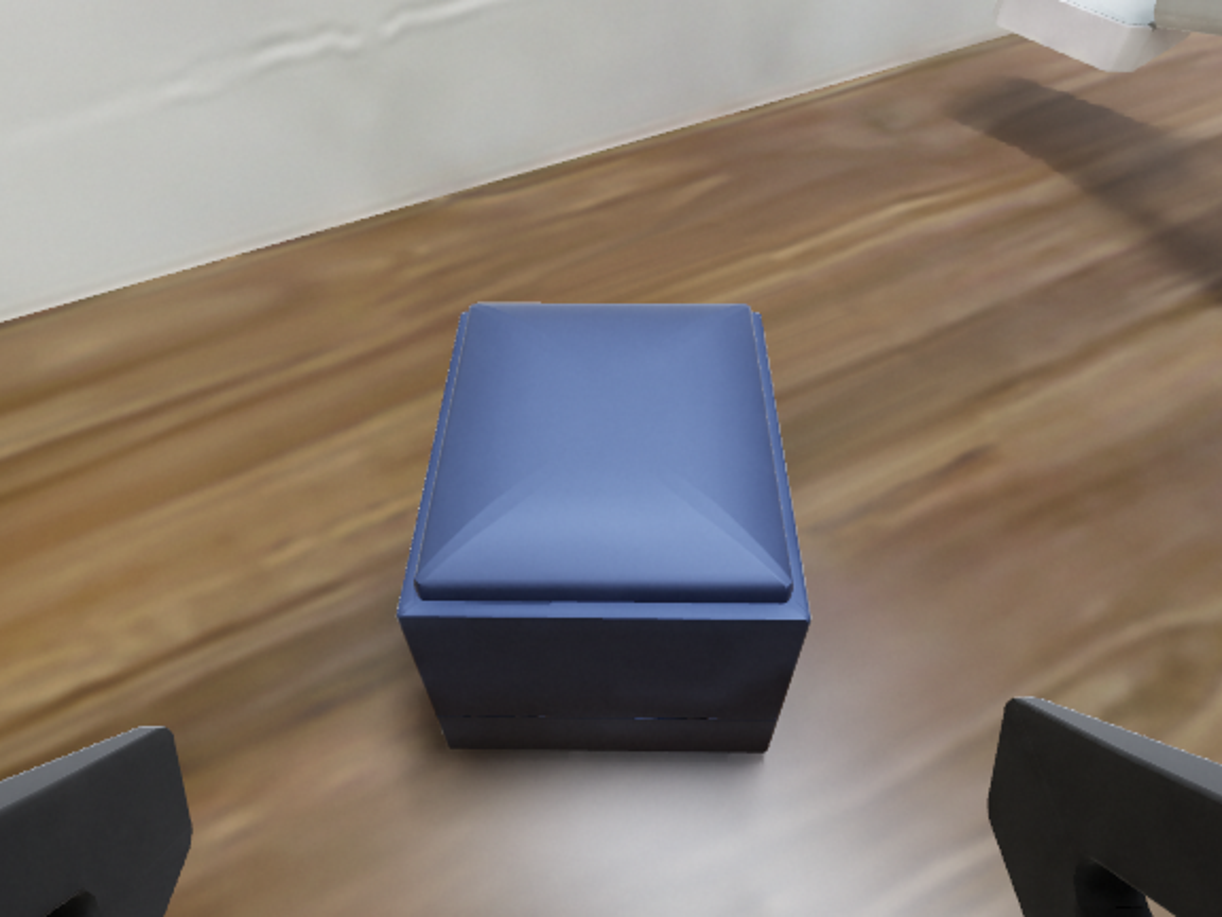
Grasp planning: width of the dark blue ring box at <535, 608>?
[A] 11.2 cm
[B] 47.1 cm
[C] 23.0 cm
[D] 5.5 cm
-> [D] 5.5 cm
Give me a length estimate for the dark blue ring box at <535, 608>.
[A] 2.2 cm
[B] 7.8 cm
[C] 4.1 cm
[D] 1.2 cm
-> [B] 7.8 cm
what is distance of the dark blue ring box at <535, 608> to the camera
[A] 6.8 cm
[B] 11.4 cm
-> [B] 11.4 cm
